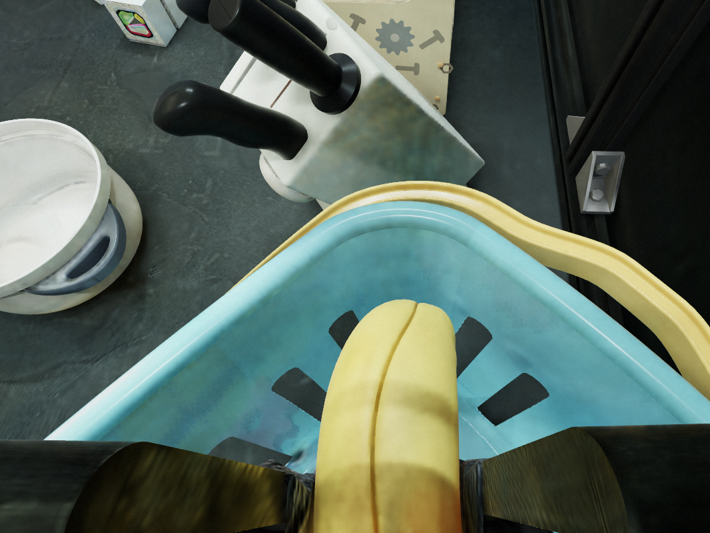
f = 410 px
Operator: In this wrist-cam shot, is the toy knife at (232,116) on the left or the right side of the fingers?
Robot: Left.
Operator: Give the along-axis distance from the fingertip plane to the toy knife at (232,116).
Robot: 0.026 meters.
